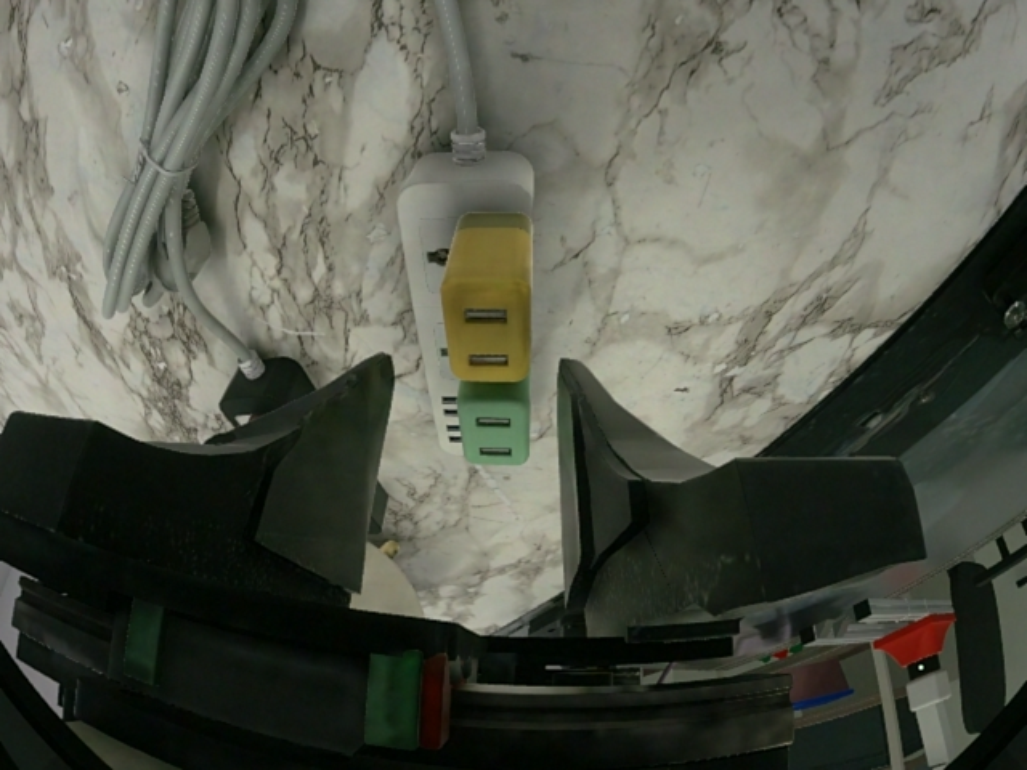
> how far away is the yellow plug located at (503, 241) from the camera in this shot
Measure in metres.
Approximately 0.153 m.
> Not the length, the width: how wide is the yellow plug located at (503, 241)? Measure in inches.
Maybe 1.0 in.
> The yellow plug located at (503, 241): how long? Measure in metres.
Around 0.058 m long.
